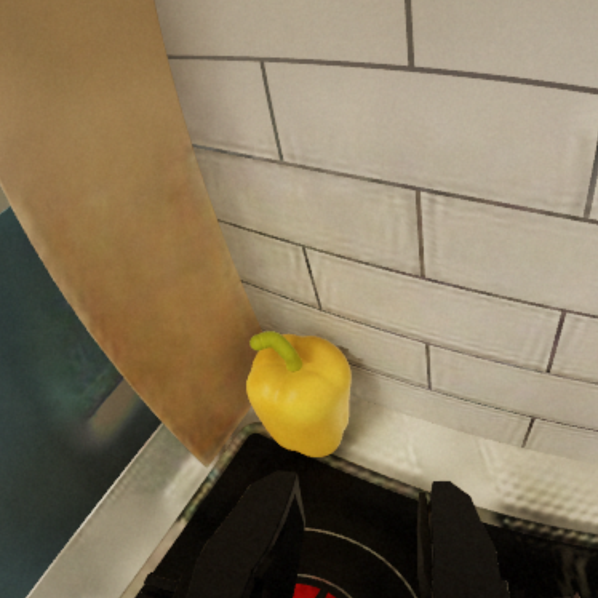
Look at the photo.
Compute the depth of the yellow bell pepper at x=314, y=382 in camera coordinates. Roughly is fine.
Answer: 20 centimetres
the spot at pixel x=8, y=368 further from lens than the spot at pixel x=581, y=498
True or false?
Answer: true
What distance is the spot at pixel x=458, y=178 from the camera at? Roughly is fine.
Answer: 12 centimetres
Camera distance of the spot at pixel x=120, y=304? Roughly is fine.
Answer: 17 centimetres
